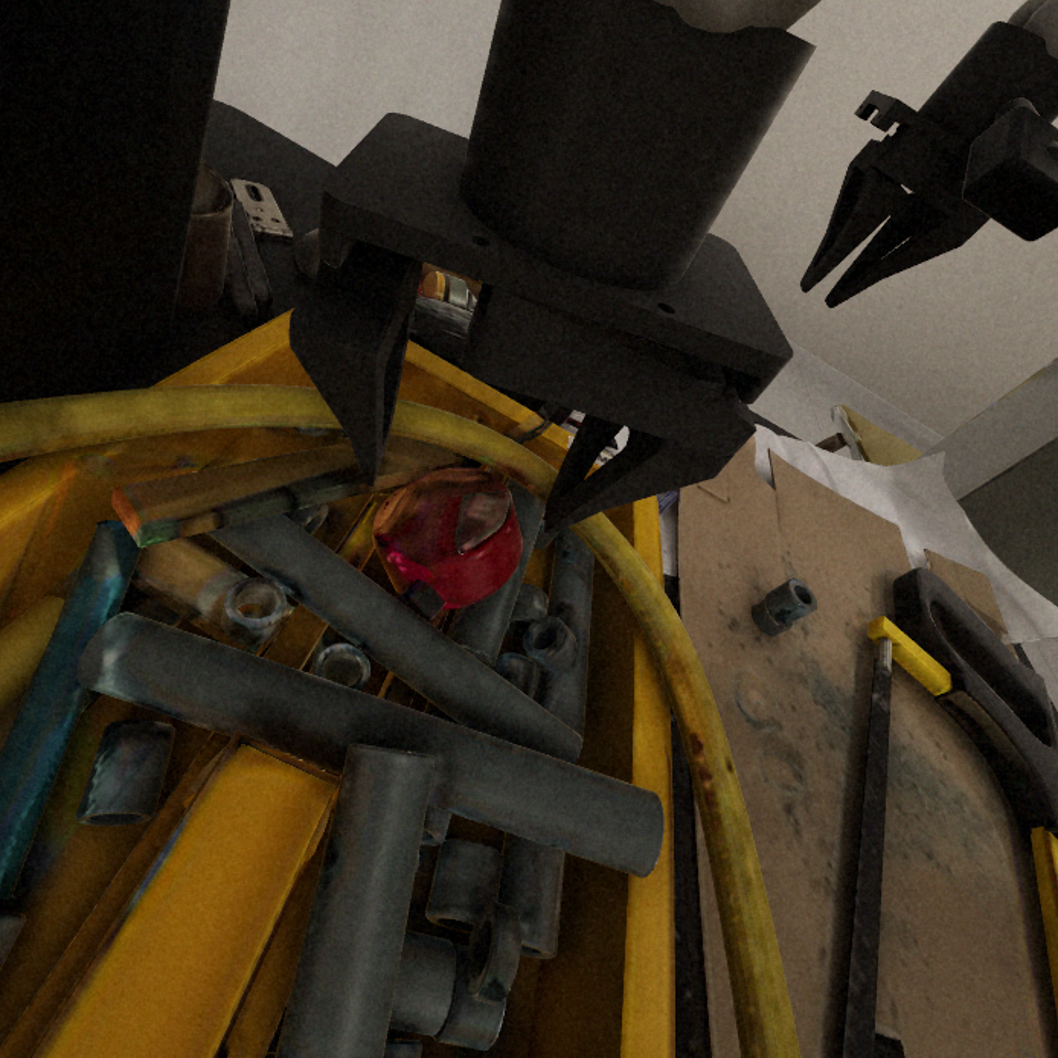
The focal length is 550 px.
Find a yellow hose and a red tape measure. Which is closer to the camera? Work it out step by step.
Yellow hose: pixel (766, 987), depth ≈ 13.7 cm
Red tape measure: pixel (436, 517), depth ≈ 19.7 cm
Compare the depths: 13.7 < 19.7
Closer: yellow hose
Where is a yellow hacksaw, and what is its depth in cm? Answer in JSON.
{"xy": [941, 625], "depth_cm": 37.1}
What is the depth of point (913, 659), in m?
0.327
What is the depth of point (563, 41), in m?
0.089
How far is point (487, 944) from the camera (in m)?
0.142
